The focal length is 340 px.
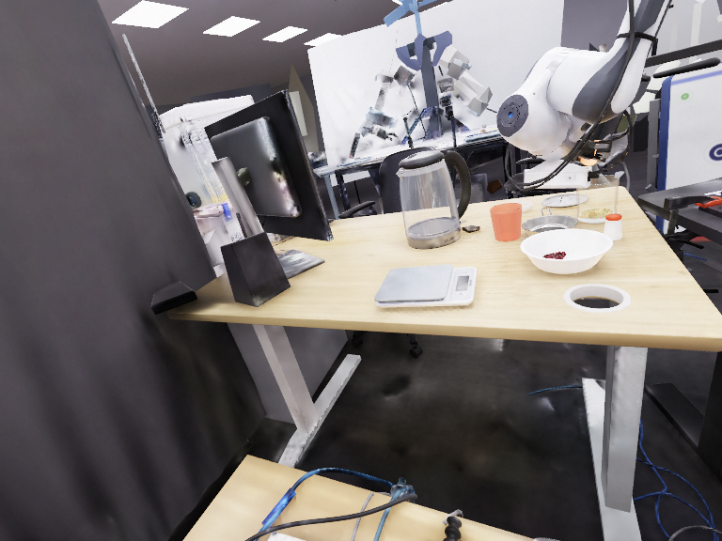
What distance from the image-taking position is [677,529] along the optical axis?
880mm

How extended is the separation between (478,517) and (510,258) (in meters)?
0.774

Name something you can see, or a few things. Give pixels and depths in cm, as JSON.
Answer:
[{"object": "clear glass kettle", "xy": [426, 208], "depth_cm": 91.4}, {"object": "black box", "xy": [246, 260], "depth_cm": 86.3}, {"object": "scale", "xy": [452, 293], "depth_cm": 68.3}, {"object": "orange-red cup", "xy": [505, 229], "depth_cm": 86.4}, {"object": "black computer monitor", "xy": [281, 170], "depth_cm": 87.3}, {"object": "white bowl", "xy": [578, 259], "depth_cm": 62.6}]

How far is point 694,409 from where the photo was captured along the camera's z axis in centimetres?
110.4

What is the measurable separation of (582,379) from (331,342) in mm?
1110

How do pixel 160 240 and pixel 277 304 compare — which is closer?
pixel 277 304

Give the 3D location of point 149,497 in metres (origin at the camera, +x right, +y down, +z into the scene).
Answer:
(-0.667, 0.717, 1.071)

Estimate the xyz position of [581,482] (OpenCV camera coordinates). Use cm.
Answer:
(65.0, 62.7, 102.7)

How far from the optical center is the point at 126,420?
101.0 cm

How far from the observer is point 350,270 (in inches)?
37.91

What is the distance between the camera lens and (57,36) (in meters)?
0.893

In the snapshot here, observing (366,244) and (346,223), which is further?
(346,223)

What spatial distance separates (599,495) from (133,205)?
158.7 cm

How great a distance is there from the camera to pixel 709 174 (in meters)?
1.984

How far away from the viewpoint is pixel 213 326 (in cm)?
129.0

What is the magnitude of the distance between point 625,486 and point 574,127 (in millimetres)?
876

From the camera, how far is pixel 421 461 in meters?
1.202

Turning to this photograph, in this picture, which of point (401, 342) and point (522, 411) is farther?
point (401, 342)
